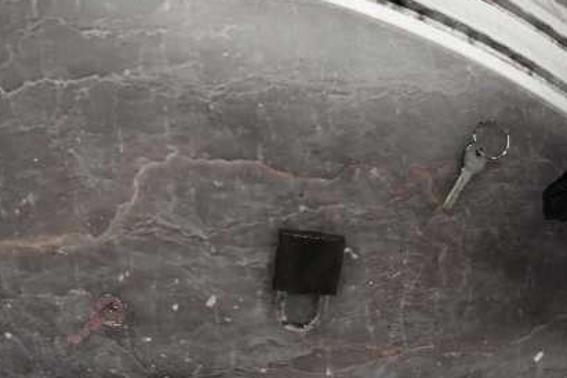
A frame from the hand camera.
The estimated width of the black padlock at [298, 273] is 3.1 cm.
